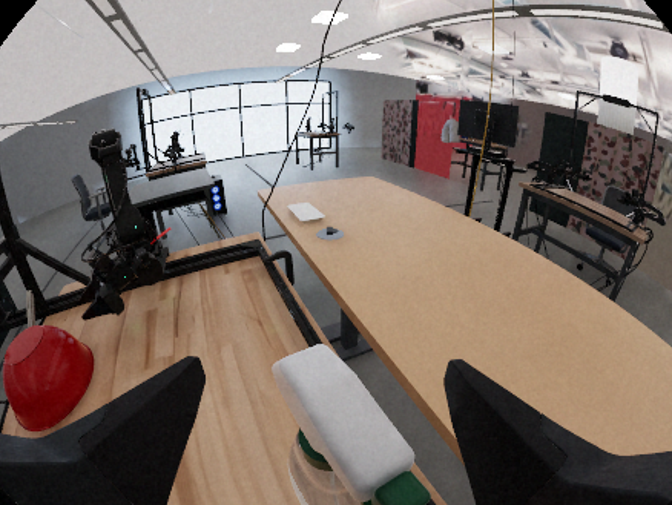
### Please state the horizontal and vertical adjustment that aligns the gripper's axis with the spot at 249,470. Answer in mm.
114 mm left, then 286 mm down

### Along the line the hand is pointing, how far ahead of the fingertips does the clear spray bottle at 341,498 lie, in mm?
roughly 17 mm

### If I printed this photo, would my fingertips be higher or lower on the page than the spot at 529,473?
higher

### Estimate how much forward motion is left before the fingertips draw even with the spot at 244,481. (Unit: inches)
roughly 4.1 in

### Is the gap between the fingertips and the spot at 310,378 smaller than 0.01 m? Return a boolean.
false

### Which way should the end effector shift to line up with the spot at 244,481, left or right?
left

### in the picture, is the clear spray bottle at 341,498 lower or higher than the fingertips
lower

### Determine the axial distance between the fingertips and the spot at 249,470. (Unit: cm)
roughly 11.9 cm

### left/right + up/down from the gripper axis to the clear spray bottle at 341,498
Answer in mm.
7 mm right, then 129 mm down

